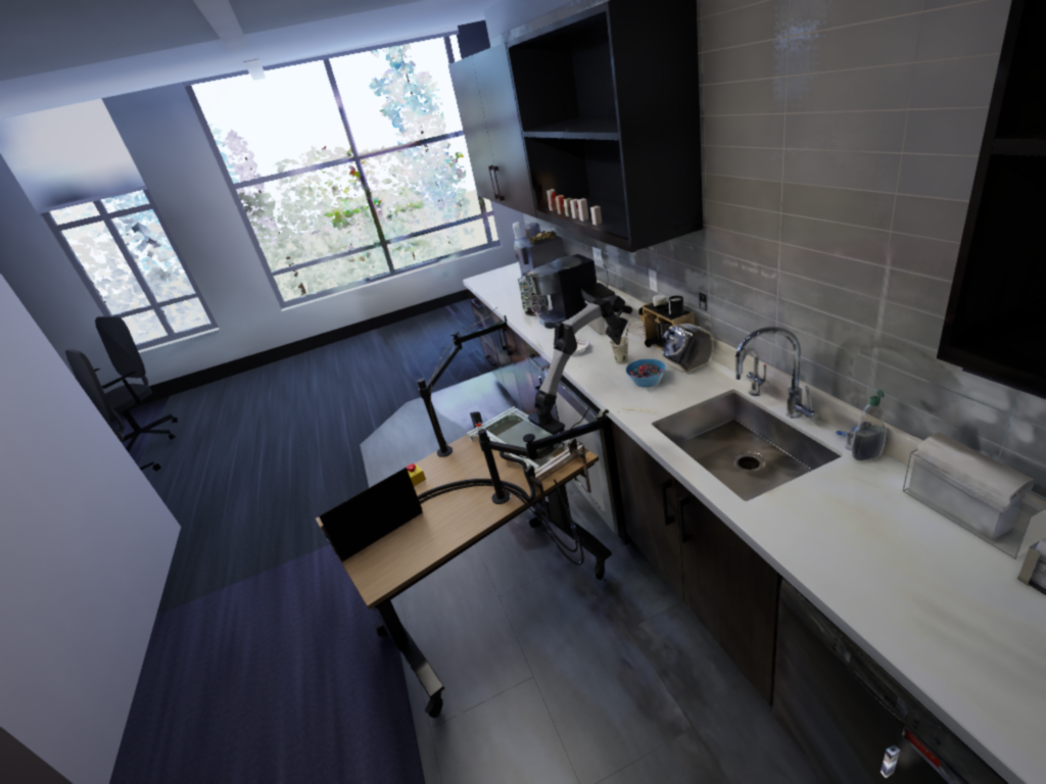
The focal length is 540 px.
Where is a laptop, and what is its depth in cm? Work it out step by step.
Pixel: (390, 509)
Edge pixels: (328, 539), (414, 491)
Apparent size = √((414 - 328)² + (539 - 491)²) = 98 px
True size ≈ 35.0 cm
Distance from the camera = focal length · true size / apparent size = 540 · 35.0 / 98 = 192.9 cm
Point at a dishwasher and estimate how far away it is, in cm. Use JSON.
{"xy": [816, 666], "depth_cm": 151.1}
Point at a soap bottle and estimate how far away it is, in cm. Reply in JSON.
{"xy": [871, 434], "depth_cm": 171.0}
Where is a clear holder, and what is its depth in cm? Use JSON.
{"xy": [941, 497], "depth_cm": 151.1}
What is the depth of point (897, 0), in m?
1.295
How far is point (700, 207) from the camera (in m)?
2.215
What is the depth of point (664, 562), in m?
2.383
